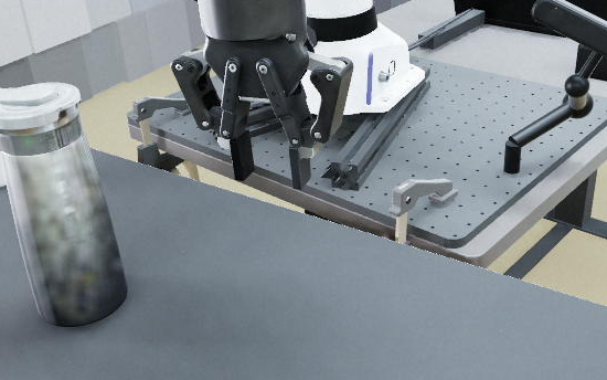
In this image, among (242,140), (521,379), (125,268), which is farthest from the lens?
(125,268)

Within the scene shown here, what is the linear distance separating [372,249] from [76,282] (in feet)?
1.065

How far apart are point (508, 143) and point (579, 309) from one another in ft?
0.984

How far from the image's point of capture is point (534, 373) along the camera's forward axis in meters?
0.673

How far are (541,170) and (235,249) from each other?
0.425 meters

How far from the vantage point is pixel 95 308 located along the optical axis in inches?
30.17

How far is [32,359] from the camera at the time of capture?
2.400ft

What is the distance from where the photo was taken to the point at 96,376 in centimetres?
70.6

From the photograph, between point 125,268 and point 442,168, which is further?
point 442,168

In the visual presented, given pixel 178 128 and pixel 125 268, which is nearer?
pixel 125 268

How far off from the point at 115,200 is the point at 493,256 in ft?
1.604

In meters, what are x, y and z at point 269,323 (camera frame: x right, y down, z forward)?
(-0.034, 0.133, 0.756)

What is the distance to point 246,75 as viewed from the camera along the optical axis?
0.544 m

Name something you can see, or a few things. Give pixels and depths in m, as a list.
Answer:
- round lid (19, 108): 0.675 m
- silver container (43, 168): 0.687 m

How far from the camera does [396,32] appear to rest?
5.207 ft

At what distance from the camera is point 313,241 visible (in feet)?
2.884

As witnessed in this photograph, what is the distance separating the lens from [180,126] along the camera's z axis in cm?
119.9

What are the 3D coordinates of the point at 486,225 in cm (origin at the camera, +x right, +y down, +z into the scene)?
(22.0, 4.3, 91.4)
